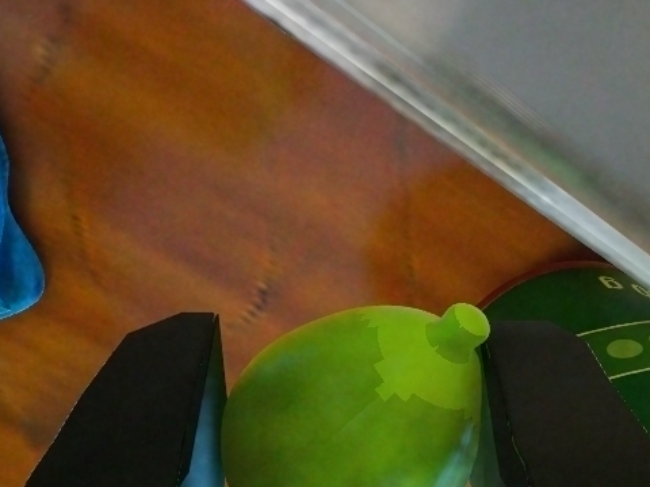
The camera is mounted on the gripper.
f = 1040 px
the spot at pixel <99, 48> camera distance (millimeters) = 211
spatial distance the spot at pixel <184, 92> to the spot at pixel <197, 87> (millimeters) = 3
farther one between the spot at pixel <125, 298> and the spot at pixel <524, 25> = spot at pixel <125, 298>
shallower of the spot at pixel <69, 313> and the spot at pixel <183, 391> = spot at pixel <183, 391>
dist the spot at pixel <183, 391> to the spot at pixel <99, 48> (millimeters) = 108
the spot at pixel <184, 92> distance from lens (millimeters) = 218
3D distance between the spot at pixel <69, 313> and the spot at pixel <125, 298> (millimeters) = 12
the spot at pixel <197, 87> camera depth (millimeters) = 218
